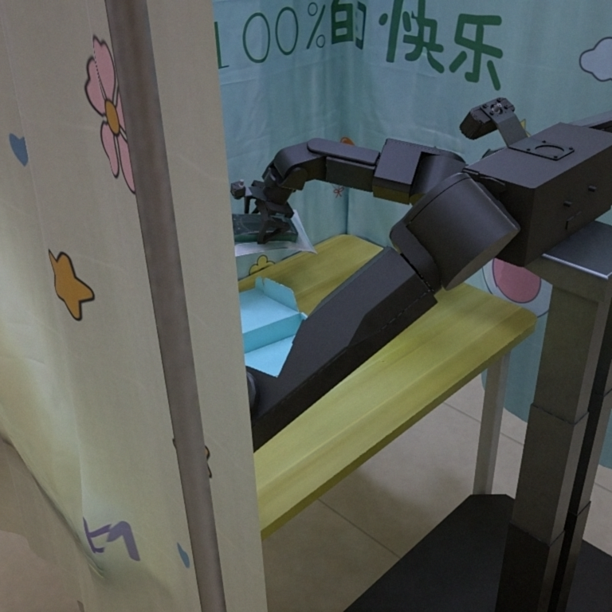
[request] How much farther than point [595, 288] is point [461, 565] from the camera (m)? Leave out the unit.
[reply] 0.67
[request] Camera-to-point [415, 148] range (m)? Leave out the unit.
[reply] 1.51
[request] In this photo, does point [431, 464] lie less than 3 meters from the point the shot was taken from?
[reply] yep
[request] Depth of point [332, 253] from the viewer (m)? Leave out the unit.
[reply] 1.90
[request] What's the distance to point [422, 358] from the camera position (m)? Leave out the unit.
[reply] 1.51
